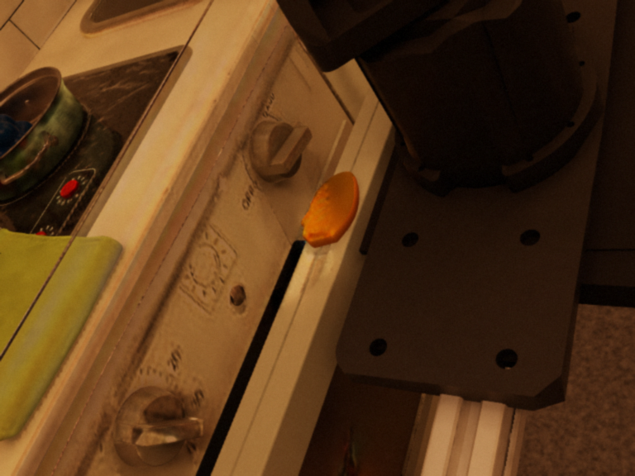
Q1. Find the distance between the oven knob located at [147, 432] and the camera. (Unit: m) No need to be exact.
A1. 0.30 metres

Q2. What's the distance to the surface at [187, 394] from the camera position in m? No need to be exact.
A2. 0.36 metres

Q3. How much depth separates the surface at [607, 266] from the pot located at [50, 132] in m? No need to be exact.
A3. 0.21 metres

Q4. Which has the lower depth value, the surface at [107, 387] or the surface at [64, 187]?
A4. the surface at [107, 387]

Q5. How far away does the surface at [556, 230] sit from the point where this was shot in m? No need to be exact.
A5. 0.19 metres

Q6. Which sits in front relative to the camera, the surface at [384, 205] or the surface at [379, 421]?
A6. the surface at [384, 205]

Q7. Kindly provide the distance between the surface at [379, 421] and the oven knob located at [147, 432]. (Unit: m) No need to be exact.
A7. 0.26 metres

